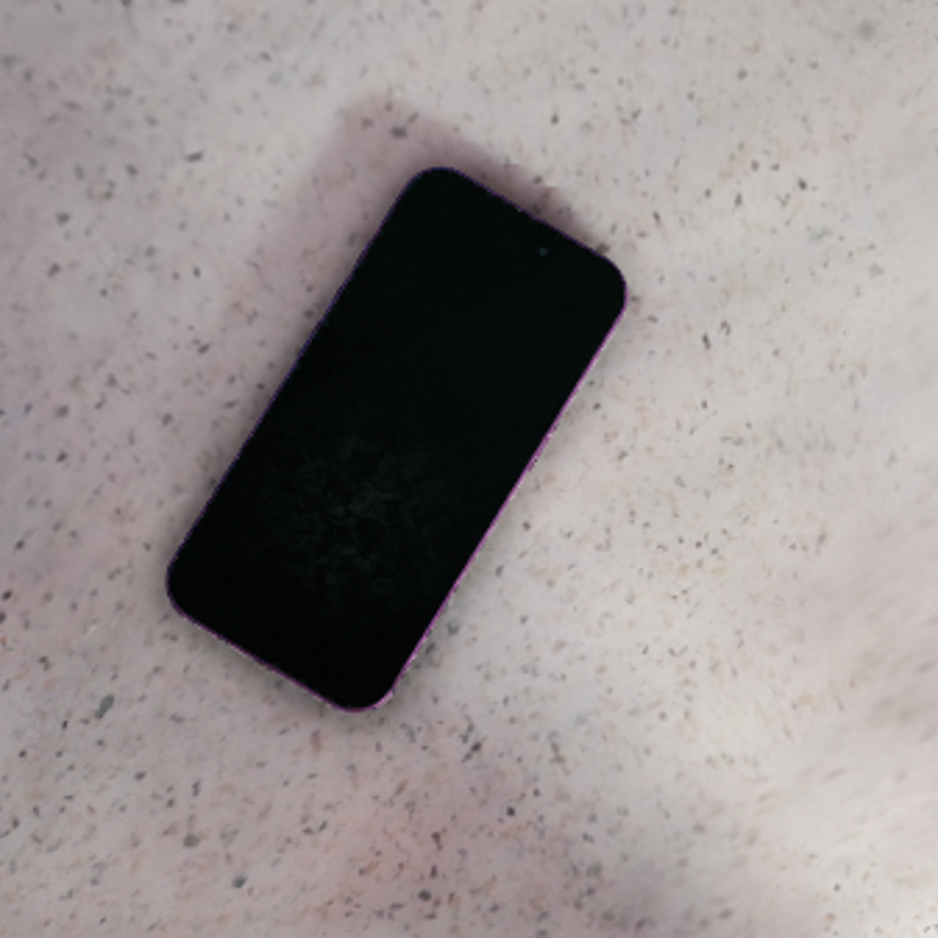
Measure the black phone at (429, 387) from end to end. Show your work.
True size ≈ 14.7 cm
Edge pixels: (258, 663), (536, 215)
Size in pixels = sqrt((536 - 258)^2 + (663 - 215)^2) = 527 px
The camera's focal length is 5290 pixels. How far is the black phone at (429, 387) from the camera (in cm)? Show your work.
Depth = focal length * true size / size in pixels = 5290 * 14.7 / 527 = 147.6 cm
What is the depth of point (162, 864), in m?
1.452
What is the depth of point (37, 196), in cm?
148.6
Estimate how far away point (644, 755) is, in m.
1.461
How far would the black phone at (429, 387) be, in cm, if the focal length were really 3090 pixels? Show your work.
Depth = focal length * true size / size in pixels = 3090 * 14.7 / 527 = 86.2 cm
